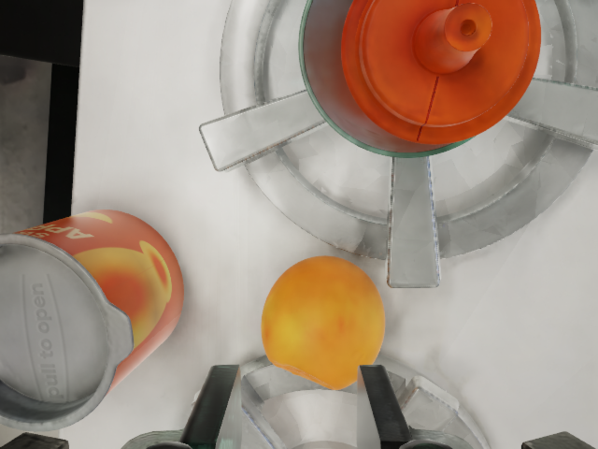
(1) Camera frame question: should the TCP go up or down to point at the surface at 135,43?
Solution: Up.
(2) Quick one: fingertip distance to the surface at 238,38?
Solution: About 123 millimeters.
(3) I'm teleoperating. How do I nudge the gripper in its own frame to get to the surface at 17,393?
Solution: Left 98 millimeters, down 25 millimeters, forward 53 millimeters.
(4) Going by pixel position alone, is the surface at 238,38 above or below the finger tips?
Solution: Above.
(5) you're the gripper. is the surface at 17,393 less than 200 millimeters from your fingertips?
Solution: Yes.
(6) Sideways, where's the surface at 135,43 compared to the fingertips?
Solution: Left 62 millimeters.
